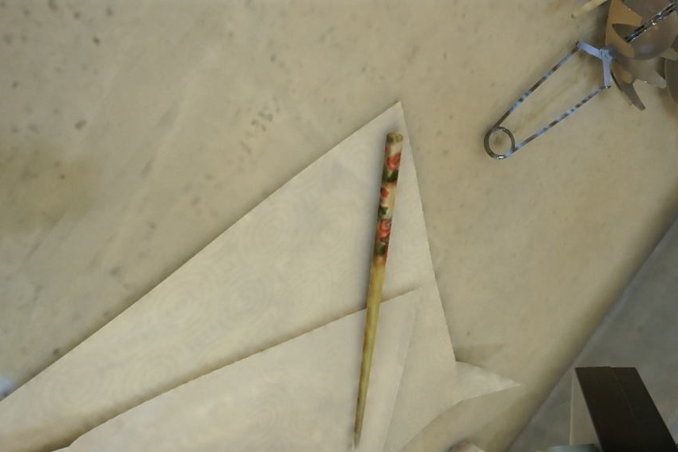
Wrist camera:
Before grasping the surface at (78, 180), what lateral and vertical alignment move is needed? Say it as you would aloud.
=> One hundred sixty-seven millimetres left, eleven millimetres up.
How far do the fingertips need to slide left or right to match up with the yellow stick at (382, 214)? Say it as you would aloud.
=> Sixty-three millimetres left.
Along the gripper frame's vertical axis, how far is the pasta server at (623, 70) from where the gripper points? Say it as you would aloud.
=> Thirty-five millimetres up.
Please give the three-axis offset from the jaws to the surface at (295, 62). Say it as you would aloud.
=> Ninety-four millimetres left, fifty millimetres up, two hundred forty-two millimetres forward.
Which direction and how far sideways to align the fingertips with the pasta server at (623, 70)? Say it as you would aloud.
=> Seventy-nine millimetres right.
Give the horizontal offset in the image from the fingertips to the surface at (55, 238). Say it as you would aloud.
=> One hundred seventy-eight millimetres left.
